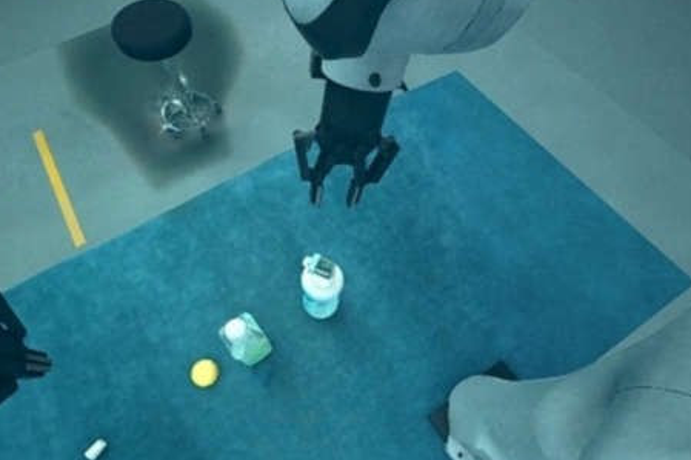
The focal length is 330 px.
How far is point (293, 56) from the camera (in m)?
1.95
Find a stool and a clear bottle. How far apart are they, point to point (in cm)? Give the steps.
Stool: at (130, 28), depth ≈ 121.8 cm
Clear bottle: at (256, 345), depth ≈ 50.0 cm
Difference in the image plane ≈ 115.9 cm
Depth difference = 121.8 - 50.0 = 71.8 cm
Straight-line distance = sqrt(difference in the image plane^2 + depth difference^2) = sqrt(115.9^2 + 71.8^2) = 136.3 cm
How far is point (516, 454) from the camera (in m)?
0.42
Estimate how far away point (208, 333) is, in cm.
62.7
